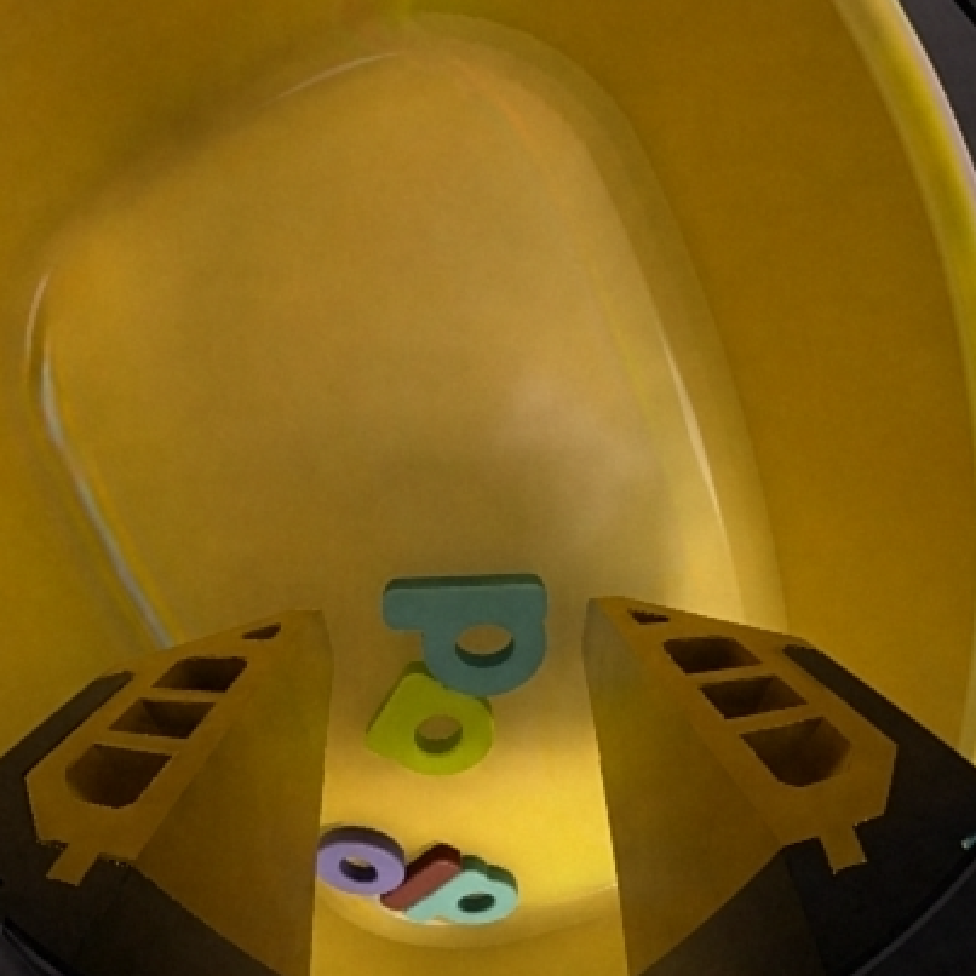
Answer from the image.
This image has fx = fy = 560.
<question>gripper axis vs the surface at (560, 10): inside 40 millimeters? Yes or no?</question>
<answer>No</answer>
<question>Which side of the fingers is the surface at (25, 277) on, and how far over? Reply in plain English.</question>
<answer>86 millimeters to the left to line up with the surface at (25, 277).</answer>
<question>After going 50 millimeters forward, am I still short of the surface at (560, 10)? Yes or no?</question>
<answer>No</answer>
